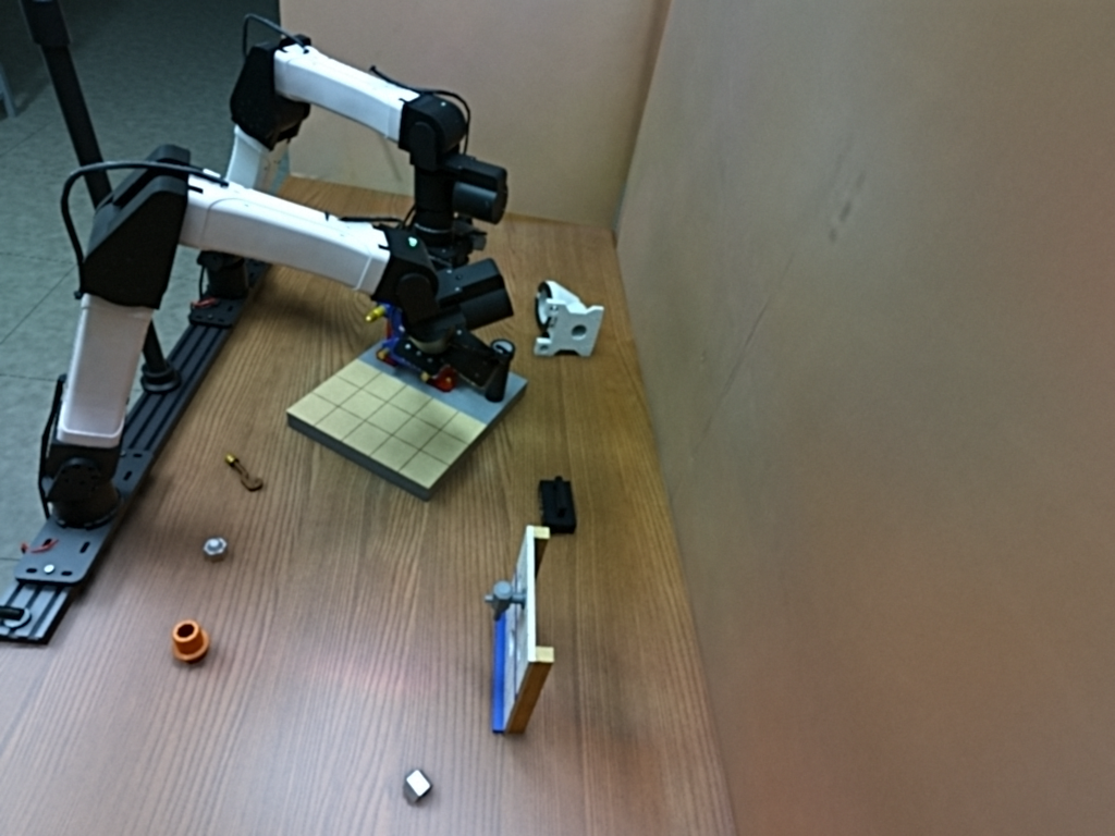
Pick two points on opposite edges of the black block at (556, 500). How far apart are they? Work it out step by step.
Physical size ~ 7.8 cm
Endpoints: (554, 480), (560, 533)
Size in the image = sqrt((560 - 554)**2 + (533 - 480)**2) = 53 px
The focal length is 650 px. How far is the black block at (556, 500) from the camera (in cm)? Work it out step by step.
Distance from the camera = focal length * physical size / size in the image = 650 * 7.8 / 53 = 95.7 cm
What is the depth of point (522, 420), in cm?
110.4
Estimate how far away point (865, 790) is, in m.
0.509
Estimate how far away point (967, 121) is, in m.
0.478
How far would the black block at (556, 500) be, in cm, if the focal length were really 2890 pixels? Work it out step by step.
Distance from the camera = focal length * physical size / size in the image = 2890 * 7.8 / 53 = 425.3 cm
